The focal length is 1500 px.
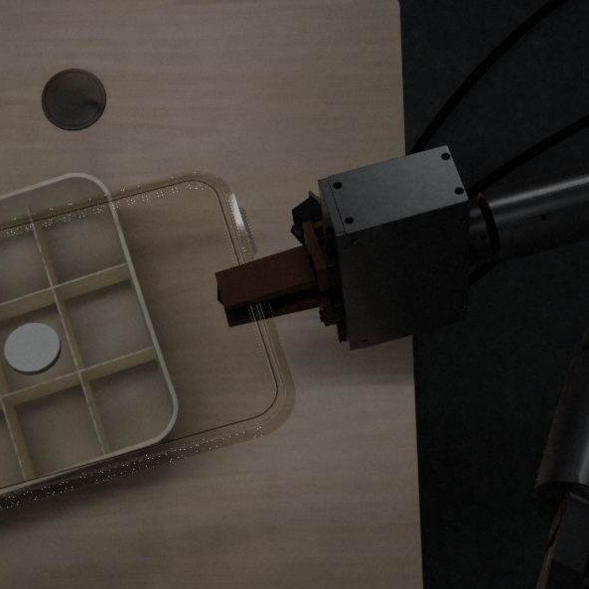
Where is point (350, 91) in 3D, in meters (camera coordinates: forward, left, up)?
(1.152, -0.043, 0.155)

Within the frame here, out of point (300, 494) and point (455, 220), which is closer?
point (455, 220)

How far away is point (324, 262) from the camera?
0.924m

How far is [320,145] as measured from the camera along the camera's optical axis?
3.754 feet

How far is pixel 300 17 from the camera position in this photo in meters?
1.163

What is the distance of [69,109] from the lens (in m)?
1.146

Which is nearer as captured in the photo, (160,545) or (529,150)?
(160,545)

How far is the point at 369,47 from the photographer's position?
1.159 meters

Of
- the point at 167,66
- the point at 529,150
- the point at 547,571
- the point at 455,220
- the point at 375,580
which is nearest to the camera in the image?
the point at 547,571

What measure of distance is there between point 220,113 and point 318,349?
0.196 metres

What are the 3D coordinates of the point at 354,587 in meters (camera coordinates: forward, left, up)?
(1.082, -0.043, -0.211)

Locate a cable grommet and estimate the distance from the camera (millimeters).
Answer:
(67,109), 1146 millimeters

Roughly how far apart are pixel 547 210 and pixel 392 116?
234 mm

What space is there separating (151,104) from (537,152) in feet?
2.471

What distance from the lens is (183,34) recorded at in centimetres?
116.0

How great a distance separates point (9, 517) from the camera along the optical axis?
1090mm

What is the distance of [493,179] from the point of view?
70.17 inches

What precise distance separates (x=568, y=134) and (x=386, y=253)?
3.037 ft
